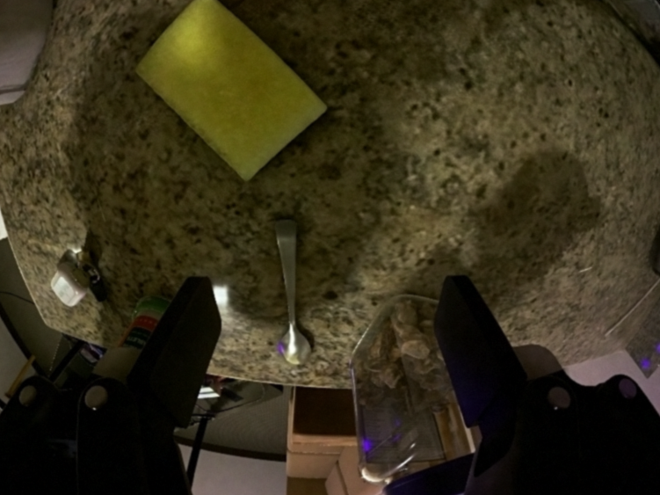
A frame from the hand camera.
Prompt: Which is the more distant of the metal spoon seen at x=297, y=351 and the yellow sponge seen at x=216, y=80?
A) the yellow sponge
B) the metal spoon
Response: B) the metal spoon

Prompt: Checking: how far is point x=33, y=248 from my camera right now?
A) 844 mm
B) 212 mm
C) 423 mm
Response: B) 212 mm

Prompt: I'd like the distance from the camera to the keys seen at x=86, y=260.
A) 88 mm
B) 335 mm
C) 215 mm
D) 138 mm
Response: C) 215 mm

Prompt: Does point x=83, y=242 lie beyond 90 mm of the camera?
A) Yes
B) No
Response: A) Yes

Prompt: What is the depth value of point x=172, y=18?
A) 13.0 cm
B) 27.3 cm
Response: A) 13.0 cm

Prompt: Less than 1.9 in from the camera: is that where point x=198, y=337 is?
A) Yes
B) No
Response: B) No

